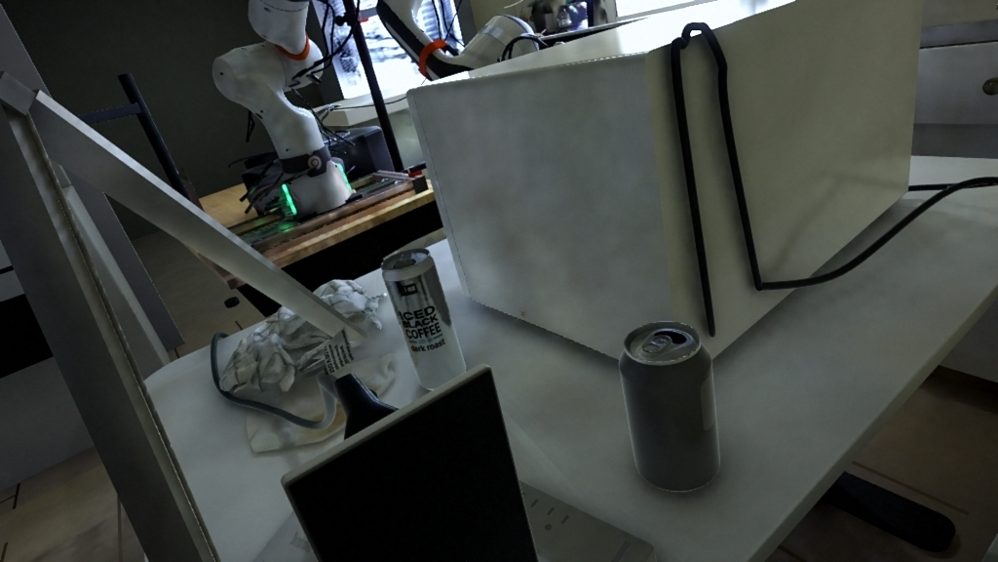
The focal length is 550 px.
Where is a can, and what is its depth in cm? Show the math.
Location: (667, 355)
Edge pixels: (658, 322), (686, 491)
Size in pixels = √((686 - 658)² + (491 - 322)²) = 171 px
Actual size ≈ 12.8 cm
Distance = focal length × actual size / size in pixels = 550 × 12.8 / 171 = 41.2 cm
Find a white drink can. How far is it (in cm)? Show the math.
Location: (400, 278)
Edge pixels: (399, 326), (449, 310)
Size in pixels = √((449 - 399)² + (326 - 310)²) = 52 px
Actual size ≈ 5.6 cm
Distance = focal length × actual size / size in pixels = 550 × 5.6 / 52 = 59.2 cm
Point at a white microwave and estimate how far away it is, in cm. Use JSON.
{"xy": [561, 156], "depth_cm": 51.1}
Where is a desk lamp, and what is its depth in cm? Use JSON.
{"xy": [66, 299], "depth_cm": 28.8}
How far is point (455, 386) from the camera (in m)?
0.174
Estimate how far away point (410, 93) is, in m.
0.680
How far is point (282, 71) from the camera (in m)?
1.224
